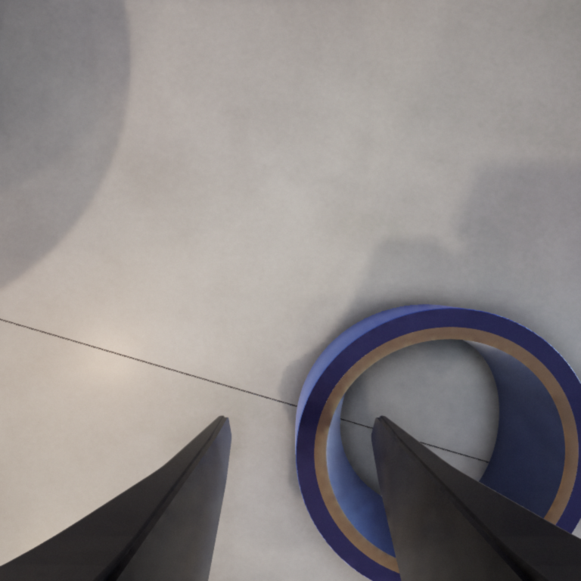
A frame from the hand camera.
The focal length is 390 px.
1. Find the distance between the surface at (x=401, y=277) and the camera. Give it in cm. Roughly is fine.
15
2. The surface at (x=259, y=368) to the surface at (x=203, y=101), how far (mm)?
106
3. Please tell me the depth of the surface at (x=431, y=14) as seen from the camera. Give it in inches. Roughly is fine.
6
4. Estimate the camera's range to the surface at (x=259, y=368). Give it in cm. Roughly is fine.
15
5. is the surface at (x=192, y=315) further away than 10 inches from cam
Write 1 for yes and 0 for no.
0
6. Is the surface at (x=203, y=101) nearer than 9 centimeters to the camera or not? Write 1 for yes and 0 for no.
0
